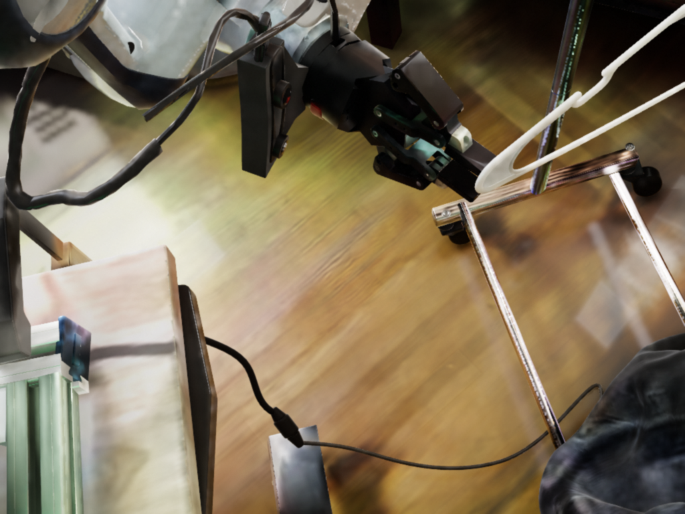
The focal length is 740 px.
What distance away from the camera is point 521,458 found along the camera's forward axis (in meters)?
1.20

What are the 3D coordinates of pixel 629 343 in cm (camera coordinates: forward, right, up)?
(125.3, 48.6, -14.6)

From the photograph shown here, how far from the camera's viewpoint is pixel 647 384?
0.90 meters

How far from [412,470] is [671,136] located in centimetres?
79.1

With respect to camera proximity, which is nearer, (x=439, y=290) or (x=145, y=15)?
(x=145, y=15)

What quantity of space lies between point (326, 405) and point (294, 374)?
0.266 feet

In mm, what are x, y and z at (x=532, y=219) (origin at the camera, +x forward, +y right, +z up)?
(1364, 351, 70)

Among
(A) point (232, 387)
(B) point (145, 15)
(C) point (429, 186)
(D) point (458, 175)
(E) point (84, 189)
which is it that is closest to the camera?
(B) point (145, 15)

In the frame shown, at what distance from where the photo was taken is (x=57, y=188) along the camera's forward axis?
1.53m

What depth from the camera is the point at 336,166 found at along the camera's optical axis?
1.46 metres

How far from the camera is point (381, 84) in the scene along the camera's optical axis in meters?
0.59

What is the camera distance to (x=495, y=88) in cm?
148.7

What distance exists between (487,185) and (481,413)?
0.73 meters

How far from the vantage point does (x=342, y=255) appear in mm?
1382

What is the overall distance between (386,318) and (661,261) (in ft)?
1.53

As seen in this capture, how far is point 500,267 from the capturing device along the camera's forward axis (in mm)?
1335

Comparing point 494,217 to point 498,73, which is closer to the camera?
point 494,217

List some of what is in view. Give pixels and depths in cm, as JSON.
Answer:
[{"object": "metal clothes rack", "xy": [461, 222], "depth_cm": 132.0}, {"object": "white hanger", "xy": [501, 166], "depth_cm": 58.2}]
